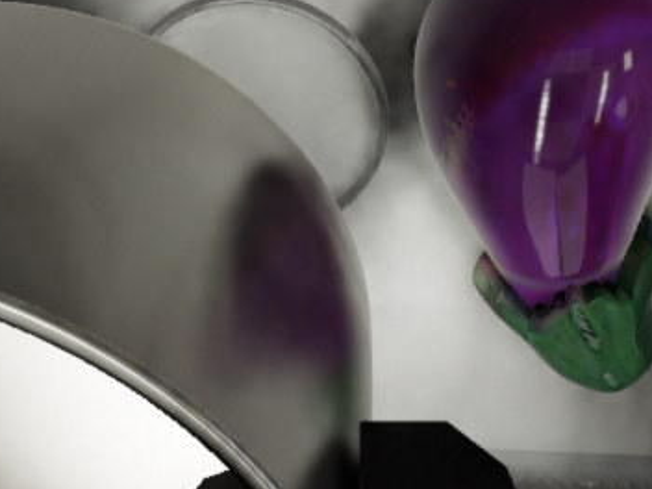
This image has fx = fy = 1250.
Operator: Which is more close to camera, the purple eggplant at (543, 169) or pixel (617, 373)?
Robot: The purple eggplant at (543, 169)
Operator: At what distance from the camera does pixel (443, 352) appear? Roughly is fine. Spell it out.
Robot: Eight inches
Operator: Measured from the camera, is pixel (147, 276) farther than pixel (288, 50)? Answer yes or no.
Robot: No
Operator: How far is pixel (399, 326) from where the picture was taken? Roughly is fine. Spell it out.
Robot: Eight inches
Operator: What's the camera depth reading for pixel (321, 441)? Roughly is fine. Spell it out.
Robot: Five inches
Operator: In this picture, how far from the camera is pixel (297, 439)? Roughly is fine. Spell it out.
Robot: Four inches
